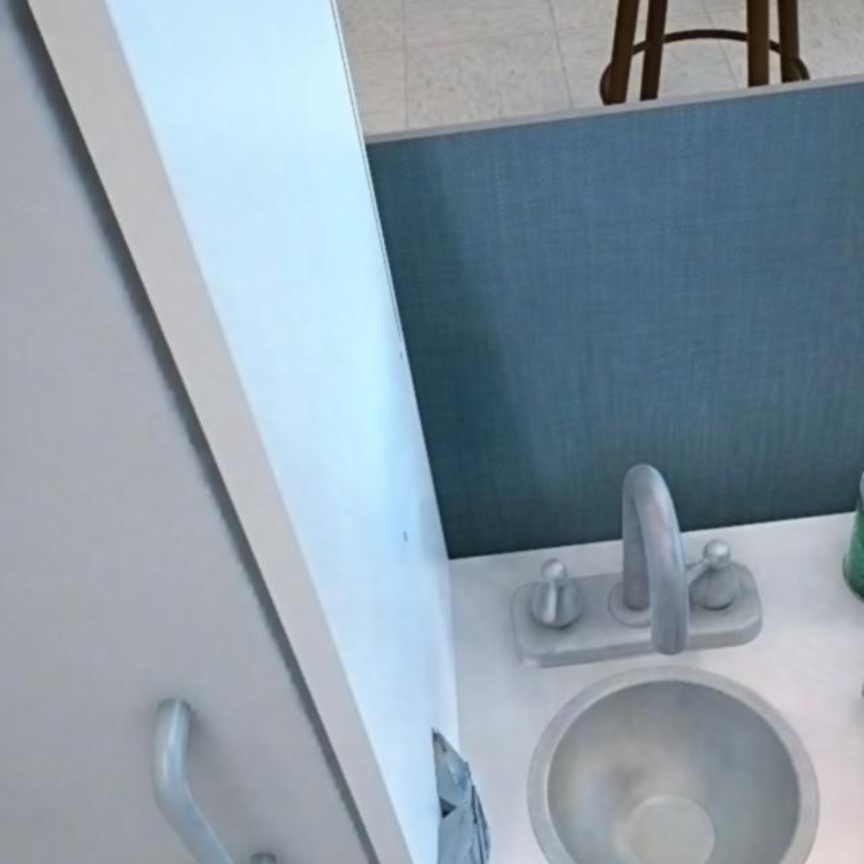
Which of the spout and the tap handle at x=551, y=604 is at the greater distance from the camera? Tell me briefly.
That's the tap handle.
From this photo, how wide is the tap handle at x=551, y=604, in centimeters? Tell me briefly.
About 2.6 centimeters.
